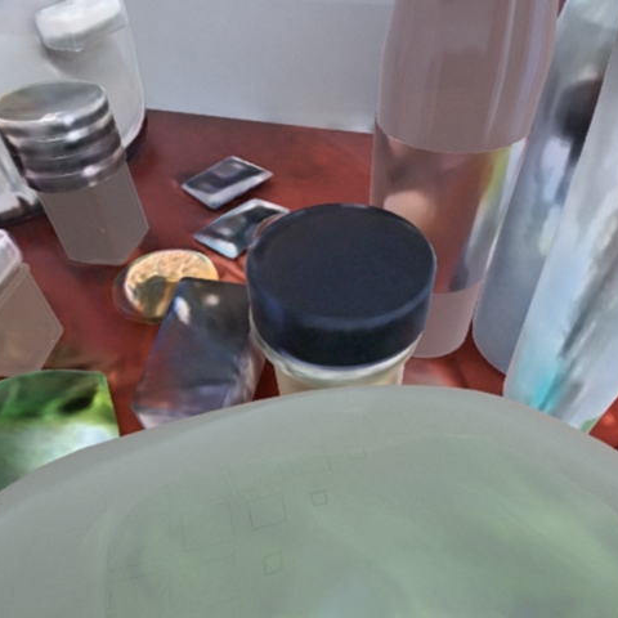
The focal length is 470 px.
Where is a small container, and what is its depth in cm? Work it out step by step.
Position in the image: (75, 139)
Edge pixels: (36, 192), (124, 148)
Apparent size = √((124 - 36)² + (192 - 148)²) = 98 px
Actual size ≈ 5.6 cm
Distance from the camera = focal length · actual size / apparent size = 470 · 5.6 / 98 = 26.9 cm
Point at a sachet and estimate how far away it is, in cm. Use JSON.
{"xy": [238, 178], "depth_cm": 38.2}
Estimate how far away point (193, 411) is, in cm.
19.4
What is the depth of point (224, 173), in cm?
38.8
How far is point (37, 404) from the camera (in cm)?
21.5
